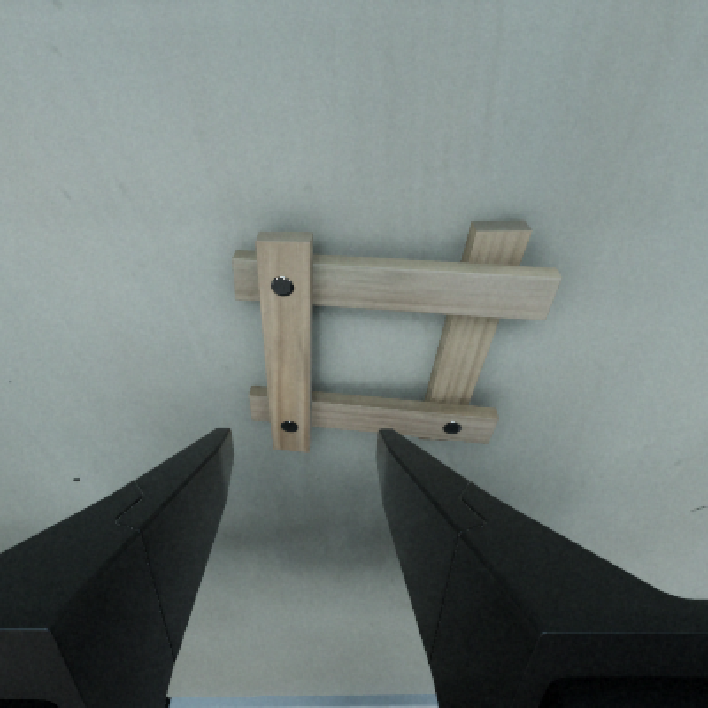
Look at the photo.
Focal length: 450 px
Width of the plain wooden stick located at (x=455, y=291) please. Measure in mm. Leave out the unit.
18
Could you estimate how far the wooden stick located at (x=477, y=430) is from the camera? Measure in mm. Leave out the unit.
199
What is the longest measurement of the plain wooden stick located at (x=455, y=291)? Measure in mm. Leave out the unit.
81
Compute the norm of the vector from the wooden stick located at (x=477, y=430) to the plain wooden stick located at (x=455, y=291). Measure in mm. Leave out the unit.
76
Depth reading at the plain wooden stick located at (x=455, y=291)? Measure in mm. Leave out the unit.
153
